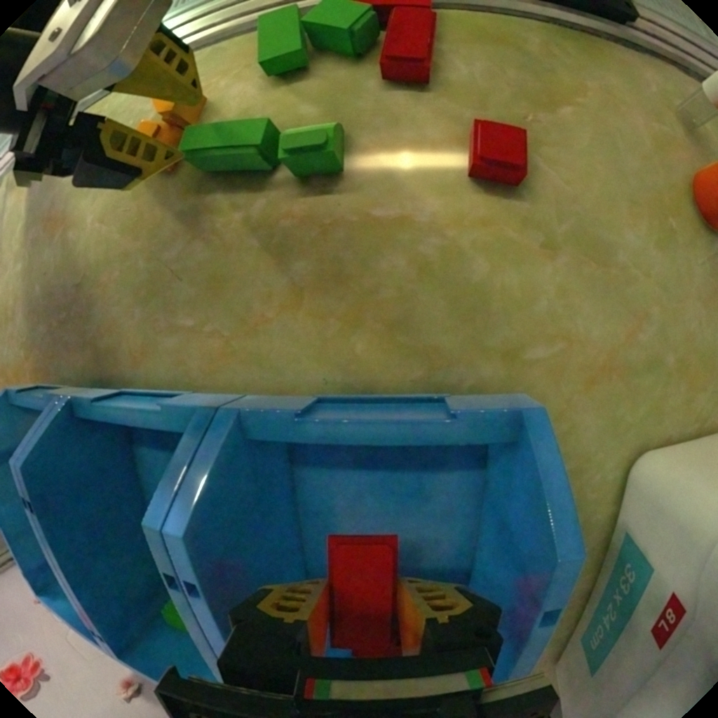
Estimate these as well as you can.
### Is the gripper going to be short of the blue container at pixel [85, 522] even after moving 0.02 meters in the direction it points? (Y/N)
Y

### How big is the sideways gap from the hand to the green toy brick at pixel [296, 156], and which way? Measure in m. Roughly is fine. Use a full sentence.
The sideways correction needed to align the end effector with the green toy brick at pixel [296, 156] is 0.04 meters to the left.

### Looking at the gripper, is the blue container at pixel [85, 522] off to its left or its right? Use a full sentence.
The blue container at pixel [85, 522] is positioned to the gripper's left.

### how far forward along the gripper's pointing direction is the green toy brick at pixel [296, 156] relative to the finger tips
Measure in m. Roughly is fine. Use a full sentence.
In the gripper's forward direction, the gap from the tips to the green toy brick at pixel [296, 156] measures 0.01 meters.

### From the wrist camera's point of view, how high or low is the green toy brick at pixel [296, 156] relative to the gripper's aim? Measure in m. Roughly is fine. Use a full sentence.
On the wrist cam picture, the green toy brick at pixel [296, 156] is away from where the fingers aim, vertically, by 0.22 meters up.

